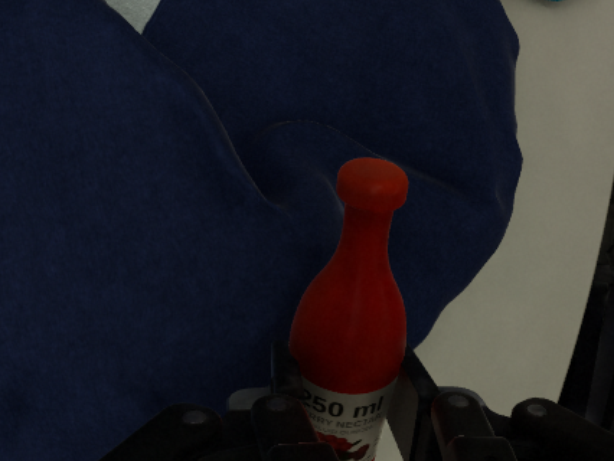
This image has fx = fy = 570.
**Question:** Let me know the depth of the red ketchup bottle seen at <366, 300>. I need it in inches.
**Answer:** 5.4 in

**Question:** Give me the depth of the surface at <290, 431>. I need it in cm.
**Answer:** 11.0 cm

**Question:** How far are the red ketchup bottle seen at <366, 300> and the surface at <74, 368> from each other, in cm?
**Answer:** 9.9 cm

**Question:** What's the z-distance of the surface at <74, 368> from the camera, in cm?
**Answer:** 17.1 cm

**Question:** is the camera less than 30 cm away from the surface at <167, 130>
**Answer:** Yep

